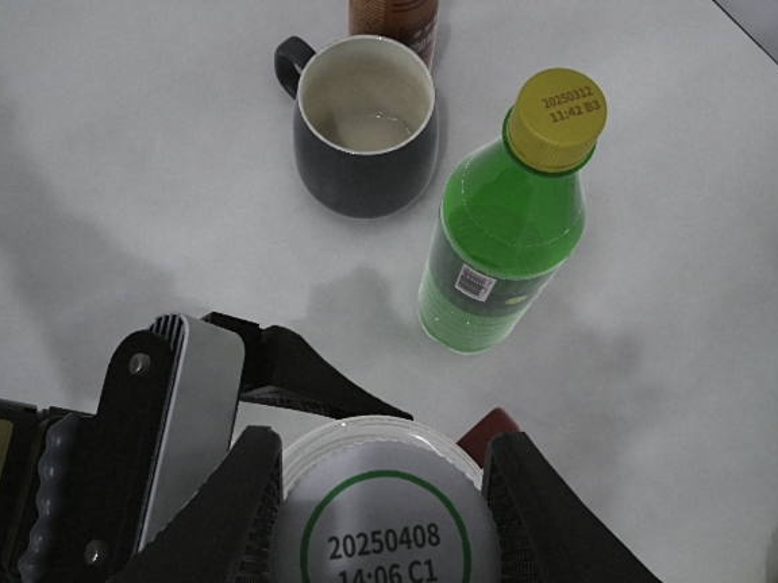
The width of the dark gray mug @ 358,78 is 8.4 cm.
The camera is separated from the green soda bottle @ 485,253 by 30.3 cm.
